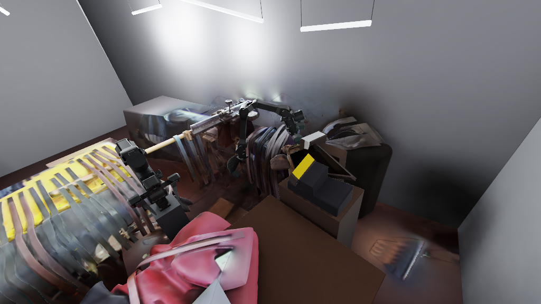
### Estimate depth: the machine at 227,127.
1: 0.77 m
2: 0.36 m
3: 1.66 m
3: 1.66 m

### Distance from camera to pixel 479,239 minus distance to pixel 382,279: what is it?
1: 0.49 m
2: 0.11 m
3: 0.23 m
1: 0.49 m

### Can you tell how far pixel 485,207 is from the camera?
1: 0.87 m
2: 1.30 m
2: 1.30 m

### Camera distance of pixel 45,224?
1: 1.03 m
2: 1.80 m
1: 1.03 m

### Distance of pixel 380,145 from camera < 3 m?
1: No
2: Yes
2: Yes

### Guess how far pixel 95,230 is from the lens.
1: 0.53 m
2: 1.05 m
2: 1.05 m

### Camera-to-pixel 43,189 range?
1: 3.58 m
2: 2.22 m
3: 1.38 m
3: 1.38 m

